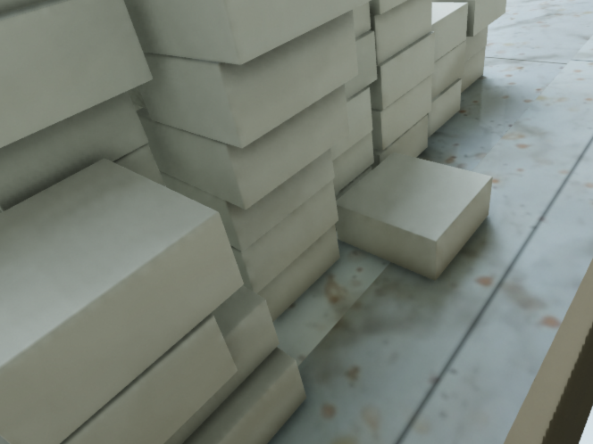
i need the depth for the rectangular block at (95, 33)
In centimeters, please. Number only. 18.9
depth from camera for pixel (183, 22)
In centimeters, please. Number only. 19.1
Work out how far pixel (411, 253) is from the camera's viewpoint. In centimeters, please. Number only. 35.5
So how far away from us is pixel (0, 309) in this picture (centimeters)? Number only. 15.2
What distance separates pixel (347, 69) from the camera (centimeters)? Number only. 25.8
